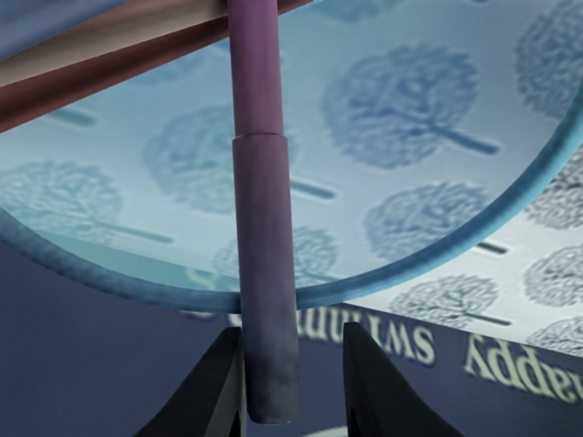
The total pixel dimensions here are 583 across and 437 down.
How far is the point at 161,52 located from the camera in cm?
10.1

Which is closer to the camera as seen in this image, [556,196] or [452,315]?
[556,196]

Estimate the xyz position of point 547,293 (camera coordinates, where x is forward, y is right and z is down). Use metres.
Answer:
(0.294, 0.123, 0.036)

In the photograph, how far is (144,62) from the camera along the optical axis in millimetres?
98

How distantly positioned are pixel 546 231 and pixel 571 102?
0.625 feet

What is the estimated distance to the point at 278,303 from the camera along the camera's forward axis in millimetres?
100

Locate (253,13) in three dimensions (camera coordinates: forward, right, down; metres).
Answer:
(0.103, -0.006, -0.034)

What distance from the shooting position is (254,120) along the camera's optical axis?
102mm

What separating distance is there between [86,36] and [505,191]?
2.56 inches

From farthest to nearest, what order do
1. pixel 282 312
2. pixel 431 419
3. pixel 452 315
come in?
1. pixel 452 315
2. pixel 282 312
3. pixel 431 419

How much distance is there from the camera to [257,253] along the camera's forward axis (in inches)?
3.94

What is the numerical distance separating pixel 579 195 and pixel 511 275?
53 mm

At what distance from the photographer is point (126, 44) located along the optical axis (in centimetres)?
9.1

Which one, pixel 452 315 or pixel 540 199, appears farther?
pixel 452 315

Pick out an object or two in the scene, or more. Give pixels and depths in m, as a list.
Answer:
- pink-purple stick (263, 92): 0.102 m

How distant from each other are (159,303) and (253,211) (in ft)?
0.07

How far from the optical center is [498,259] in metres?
0.27

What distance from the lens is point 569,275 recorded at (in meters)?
0.28
